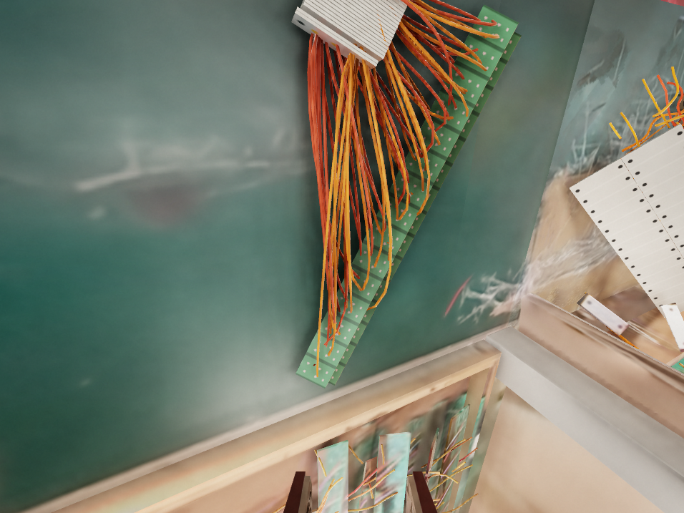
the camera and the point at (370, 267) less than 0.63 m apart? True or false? true
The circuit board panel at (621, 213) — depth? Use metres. 0.367
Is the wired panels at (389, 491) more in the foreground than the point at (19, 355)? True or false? false
